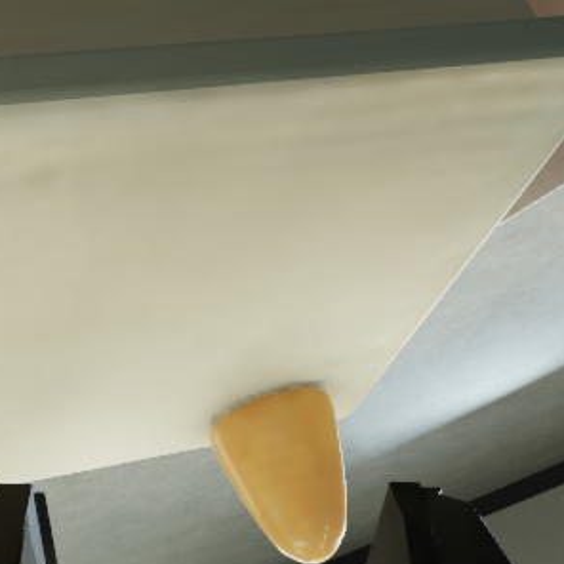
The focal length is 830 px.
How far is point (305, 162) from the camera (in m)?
0.140
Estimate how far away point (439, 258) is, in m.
0.183
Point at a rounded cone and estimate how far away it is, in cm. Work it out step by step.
Position in the image: (288, 505)
Opposite edges: (259, 398), (335, 550)
Span in the image = √((335 - 259)² + (550 - 398)²) = 170 px
Real span ≈ 4.5 cm
Distance = focal length · real span / span in the image = 830 · 4.5 / 170 = 22.0 cm
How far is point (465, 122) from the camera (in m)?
0.142
